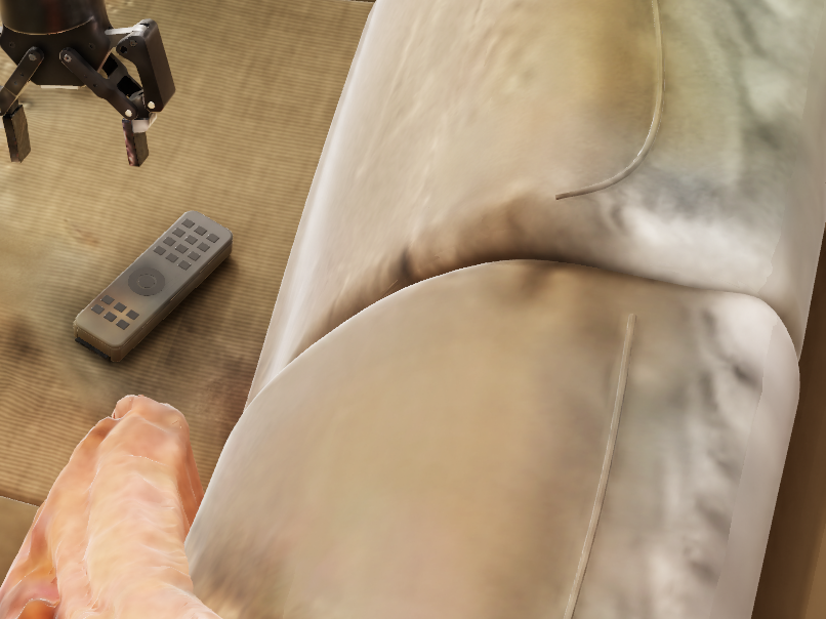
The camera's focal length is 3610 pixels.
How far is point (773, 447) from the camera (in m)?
2.001
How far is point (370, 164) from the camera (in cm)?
231.2
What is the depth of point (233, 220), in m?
2.600
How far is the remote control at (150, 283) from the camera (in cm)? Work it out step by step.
Physical size ≈ 4.5 cm
Edges: (131, 263), (174, 308)
Size in the image = √((174 − 131)² + (308 − 263)²) = 62 px
Depth = focal length × physical size ÷ size in the image = 3610 × 4.5 ÷ 62 = 262.0 cm
